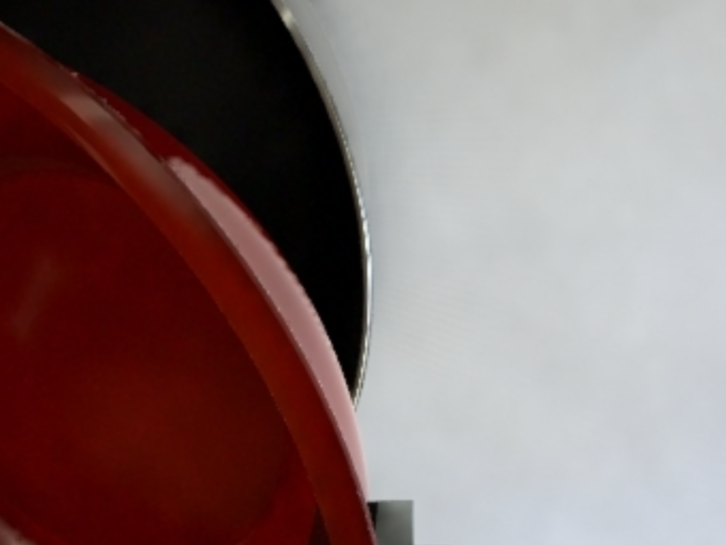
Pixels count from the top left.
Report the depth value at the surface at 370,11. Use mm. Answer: 290 mm.
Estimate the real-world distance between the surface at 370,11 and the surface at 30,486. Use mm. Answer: 182 mm.
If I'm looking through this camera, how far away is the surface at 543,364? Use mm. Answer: 330 mm.
